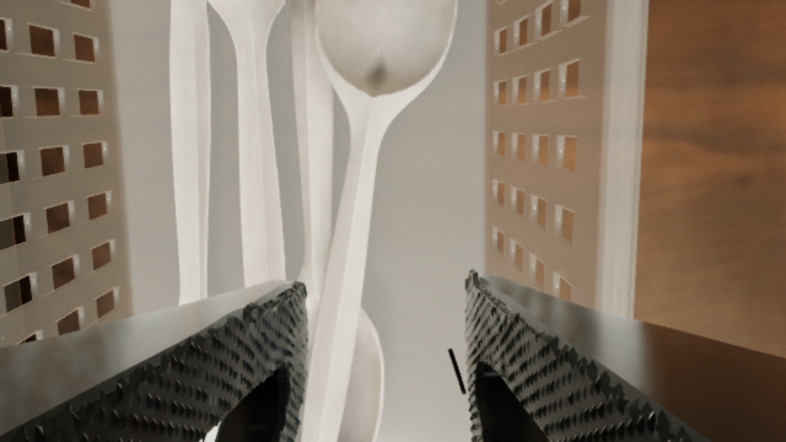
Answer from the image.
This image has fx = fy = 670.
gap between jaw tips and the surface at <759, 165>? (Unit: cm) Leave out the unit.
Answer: 15.0
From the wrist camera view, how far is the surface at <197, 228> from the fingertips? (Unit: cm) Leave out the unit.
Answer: 10.6
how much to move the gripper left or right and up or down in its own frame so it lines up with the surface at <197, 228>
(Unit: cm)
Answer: 5.5 to the left and 2.4 down
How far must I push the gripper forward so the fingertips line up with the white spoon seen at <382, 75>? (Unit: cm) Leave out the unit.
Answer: 9.8
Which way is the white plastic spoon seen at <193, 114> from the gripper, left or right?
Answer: left
